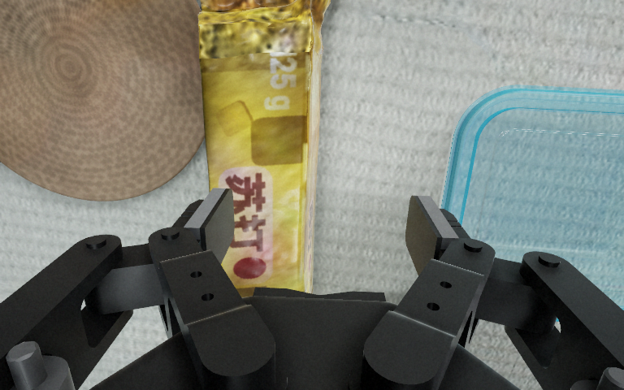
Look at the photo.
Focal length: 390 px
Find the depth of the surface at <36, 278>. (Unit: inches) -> 3.6 inches, roughly.
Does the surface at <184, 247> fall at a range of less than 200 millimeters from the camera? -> yes
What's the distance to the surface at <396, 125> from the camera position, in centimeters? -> Approximately 22.5 centimeters.
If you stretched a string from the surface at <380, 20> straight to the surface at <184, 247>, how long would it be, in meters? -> The distance is about 0.162 meters.
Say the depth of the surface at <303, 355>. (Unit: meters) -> 0.073 meters or so.
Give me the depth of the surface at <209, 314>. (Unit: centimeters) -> Depth: 7.3 centimeters.
